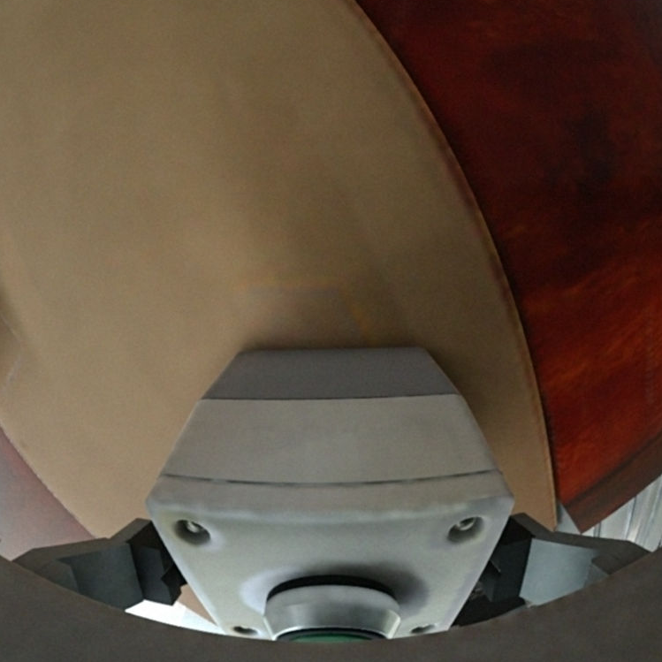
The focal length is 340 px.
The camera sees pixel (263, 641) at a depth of 2.8 centimetres.
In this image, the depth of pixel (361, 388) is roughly 8.8 centimetres.
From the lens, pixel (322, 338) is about 11.9 centimetres away.
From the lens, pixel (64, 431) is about 13.7 centimetres away.
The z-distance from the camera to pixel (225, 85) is 9.0 centimetres.
